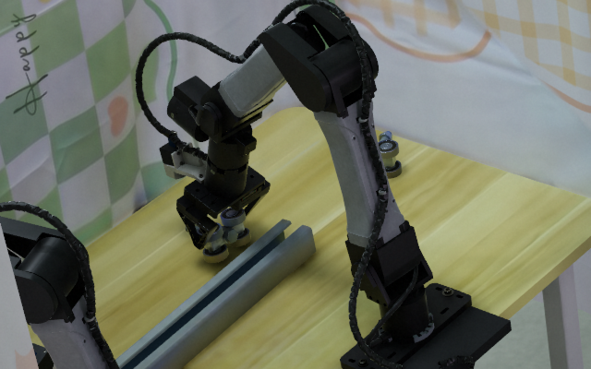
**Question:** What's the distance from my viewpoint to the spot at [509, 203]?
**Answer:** 3.12 metres

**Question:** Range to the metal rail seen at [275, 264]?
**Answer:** 3.02 metres

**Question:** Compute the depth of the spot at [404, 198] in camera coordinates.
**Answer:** 3.17 metres

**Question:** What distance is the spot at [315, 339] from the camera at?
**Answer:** 2.92 metres

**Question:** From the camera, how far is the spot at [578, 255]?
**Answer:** 3.02 metres

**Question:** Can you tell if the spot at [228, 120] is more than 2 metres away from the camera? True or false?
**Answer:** true

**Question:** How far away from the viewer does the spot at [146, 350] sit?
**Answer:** 2.93 metres

